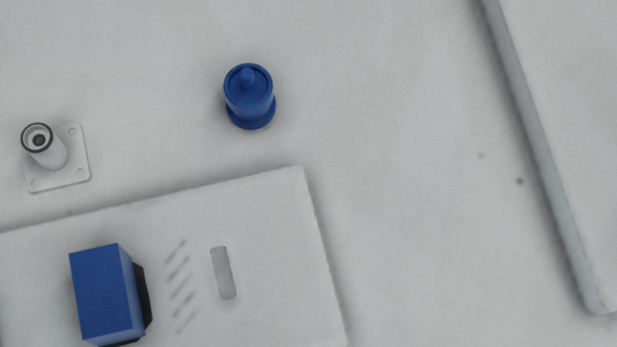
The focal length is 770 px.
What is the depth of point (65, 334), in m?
0.20
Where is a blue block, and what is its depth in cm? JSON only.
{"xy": [101, 283], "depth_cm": 18.2}
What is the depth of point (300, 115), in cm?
22.0
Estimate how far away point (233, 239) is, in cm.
20.1
